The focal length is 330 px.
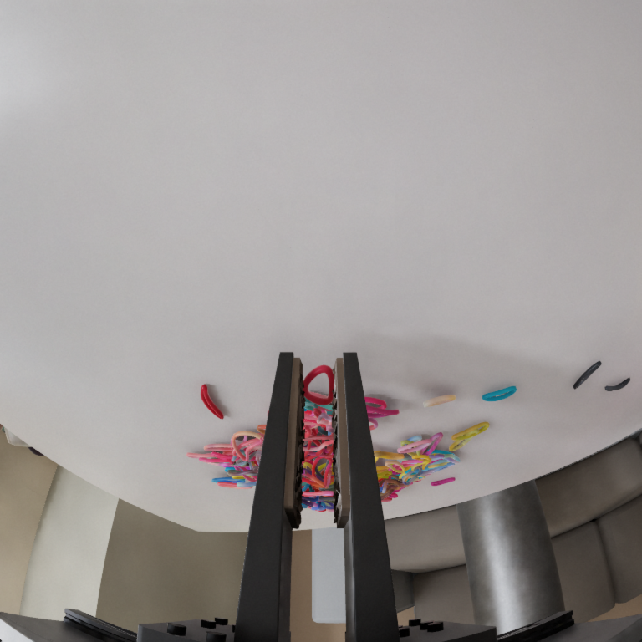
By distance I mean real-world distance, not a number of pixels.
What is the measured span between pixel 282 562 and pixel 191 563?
1550 mm

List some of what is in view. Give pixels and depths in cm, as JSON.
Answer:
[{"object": "red band", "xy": [312, 374], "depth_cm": 9.8}]

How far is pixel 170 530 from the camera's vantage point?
3.531ft

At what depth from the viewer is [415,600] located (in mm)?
955

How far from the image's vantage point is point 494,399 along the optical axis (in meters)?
0.144

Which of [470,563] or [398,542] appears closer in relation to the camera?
[470,563]

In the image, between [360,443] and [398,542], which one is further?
[398,542]

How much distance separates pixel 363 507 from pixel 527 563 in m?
0.517

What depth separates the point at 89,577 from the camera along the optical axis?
69.6cm

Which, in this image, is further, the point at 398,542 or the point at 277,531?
the point at 398,542

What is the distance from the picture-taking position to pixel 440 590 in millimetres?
943

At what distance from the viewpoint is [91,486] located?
102.0 cm

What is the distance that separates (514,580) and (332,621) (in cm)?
58.9

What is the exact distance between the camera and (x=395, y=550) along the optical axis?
28.13 inches

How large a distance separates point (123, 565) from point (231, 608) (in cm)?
68.3

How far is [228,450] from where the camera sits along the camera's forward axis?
0.174 m

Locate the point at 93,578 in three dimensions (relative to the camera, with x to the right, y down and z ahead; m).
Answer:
(-0.793, 0.898, 0.688)

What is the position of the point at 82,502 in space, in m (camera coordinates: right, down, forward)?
(-1.004, 0.765, 0.972)
